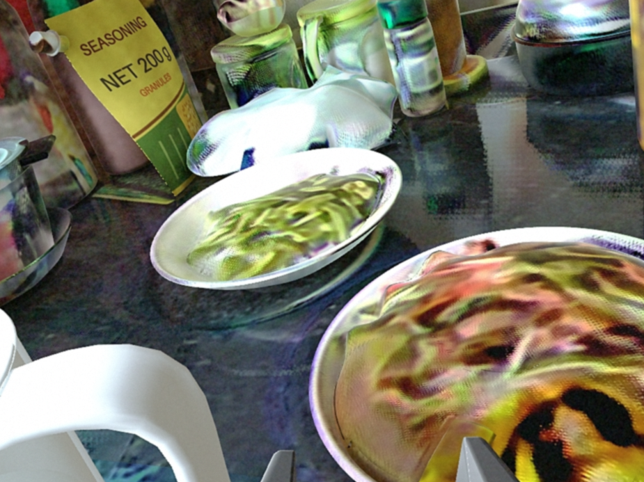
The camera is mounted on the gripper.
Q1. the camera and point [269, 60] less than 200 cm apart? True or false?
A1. True

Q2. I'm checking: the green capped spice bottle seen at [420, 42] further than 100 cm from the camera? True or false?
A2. False

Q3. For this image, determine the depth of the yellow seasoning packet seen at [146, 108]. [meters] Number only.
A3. 0.605

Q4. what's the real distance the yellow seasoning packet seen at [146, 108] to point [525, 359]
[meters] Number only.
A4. 0.465

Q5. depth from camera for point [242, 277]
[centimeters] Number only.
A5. 39.1

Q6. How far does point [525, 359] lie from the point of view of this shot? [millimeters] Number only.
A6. 244

